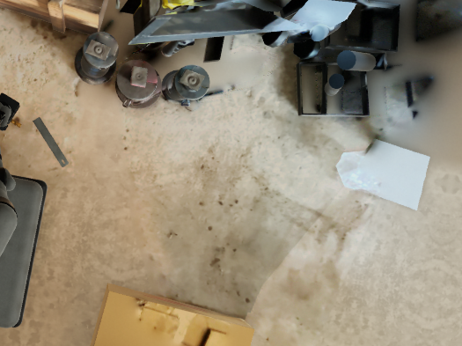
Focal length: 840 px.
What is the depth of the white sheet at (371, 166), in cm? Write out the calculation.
True span ≈ 31.1 cm
Endpoints: (340, 156), (423, 183)
Span in pixels = √((423 - 340)² + (183 - 156)²) = 87 px
Depth = focal length × true span / span in pixels = 840 × 31.1 / 87 = 300.3 cm
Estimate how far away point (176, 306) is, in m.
2.72
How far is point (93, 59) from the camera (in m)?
2.65
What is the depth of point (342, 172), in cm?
294.8
